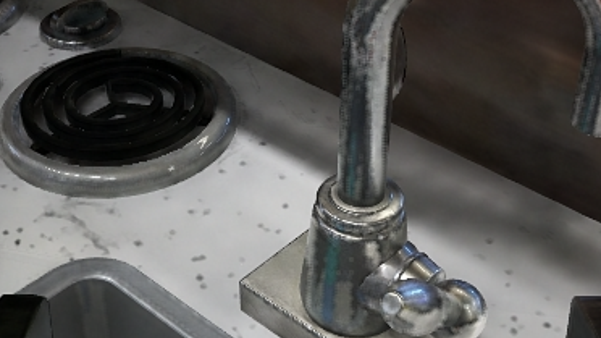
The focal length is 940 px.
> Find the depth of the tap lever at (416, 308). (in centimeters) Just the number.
31.1
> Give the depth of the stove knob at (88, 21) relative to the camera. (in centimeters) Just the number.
60.4
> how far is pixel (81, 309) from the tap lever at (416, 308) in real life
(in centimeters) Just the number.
19.4
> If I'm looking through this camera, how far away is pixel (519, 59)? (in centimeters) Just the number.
45.6
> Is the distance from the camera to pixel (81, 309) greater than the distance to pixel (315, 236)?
Yes.
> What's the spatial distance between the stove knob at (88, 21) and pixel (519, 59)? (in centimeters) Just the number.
28.8
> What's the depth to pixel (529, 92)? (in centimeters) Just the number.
46.1
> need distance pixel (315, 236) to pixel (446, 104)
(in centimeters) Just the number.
16.3
